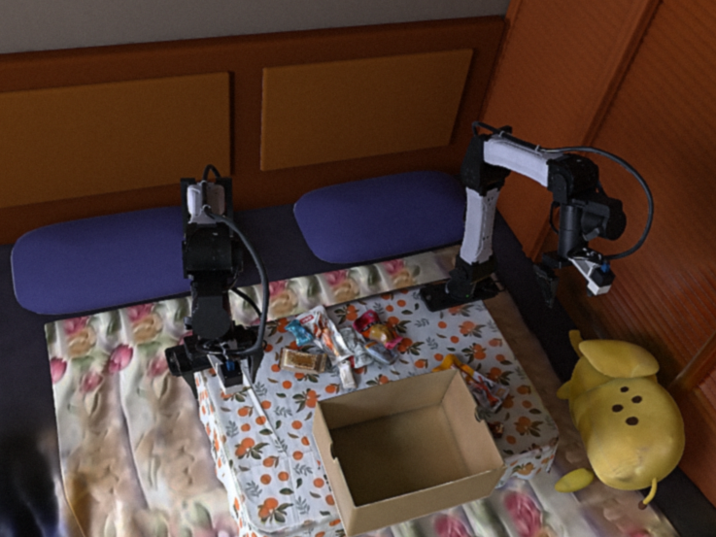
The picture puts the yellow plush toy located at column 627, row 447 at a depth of 166 centimetres.
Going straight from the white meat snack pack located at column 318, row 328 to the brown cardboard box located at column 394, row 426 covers 29 centimetres.
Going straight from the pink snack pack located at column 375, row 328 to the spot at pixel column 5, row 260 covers 110 centimetres.
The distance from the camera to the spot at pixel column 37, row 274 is 198 centimetres.
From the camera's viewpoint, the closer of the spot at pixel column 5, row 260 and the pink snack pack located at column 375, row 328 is the pink snack pack located at column 375, row 328.
